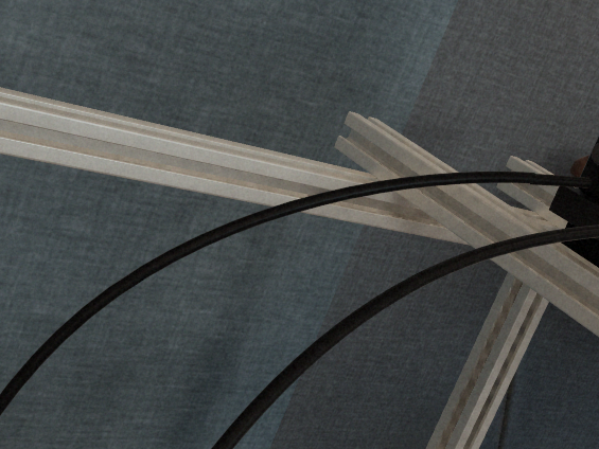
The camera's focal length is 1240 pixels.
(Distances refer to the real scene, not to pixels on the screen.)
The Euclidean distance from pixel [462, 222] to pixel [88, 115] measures 7 inches.
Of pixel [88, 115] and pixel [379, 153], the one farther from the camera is pixel [379, 153].
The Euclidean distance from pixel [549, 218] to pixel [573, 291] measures 7 inches.
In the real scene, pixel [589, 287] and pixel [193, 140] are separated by 7 inches, point to point.
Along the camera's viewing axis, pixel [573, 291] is 19 inches out.
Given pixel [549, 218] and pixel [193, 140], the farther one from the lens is pixel [549, 218].
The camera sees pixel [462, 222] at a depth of 21 inches.
